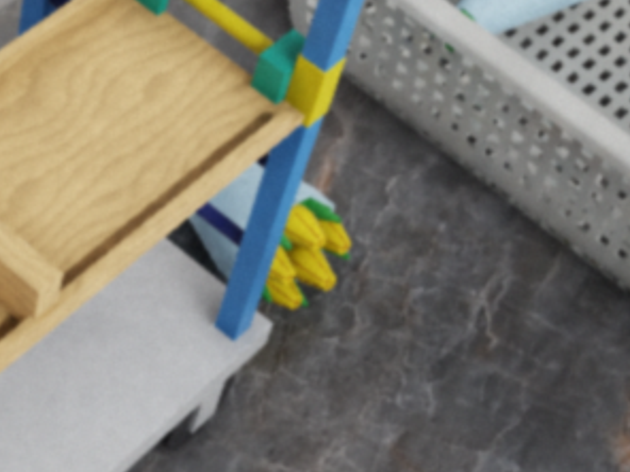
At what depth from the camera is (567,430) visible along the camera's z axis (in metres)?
0.776

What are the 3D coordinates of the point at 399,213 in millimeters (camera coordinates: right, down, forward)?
(38, -10, 828)

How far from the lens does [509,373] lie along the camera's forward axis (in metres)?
0.788

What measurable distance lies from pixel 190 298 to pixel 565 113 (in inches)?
6.62

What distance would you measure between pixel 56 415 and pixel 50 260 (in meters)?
0.134

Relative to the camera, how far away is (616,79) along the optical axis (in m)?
0.907

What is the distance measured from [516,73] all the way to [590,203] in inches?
3.20

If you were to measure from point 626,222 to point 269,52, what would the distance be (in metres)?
0.256

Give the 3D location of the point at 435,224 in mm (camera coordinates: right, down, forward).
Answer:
(54, -5, 829)

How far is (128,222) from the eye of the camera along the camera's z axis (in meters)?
0.547

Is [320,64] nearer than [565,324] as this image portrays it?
Yes

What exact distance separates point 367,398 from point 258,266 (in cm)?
13.1

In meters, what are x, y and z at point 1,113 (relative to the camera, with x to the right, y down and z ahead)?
(-0.097, -0.038, 0.561)

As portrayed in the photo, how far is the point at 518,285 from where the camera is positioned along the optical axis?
81.8 cm

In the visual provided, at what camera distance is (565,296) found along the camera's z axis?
820mm

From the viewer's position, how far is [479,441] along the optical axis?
0.763 metres

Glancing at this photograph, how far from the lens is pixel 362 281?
0.800 meters

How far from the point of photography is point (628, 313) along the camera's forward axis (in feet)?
2.699

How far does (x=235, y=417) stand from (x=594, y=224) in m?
0.183
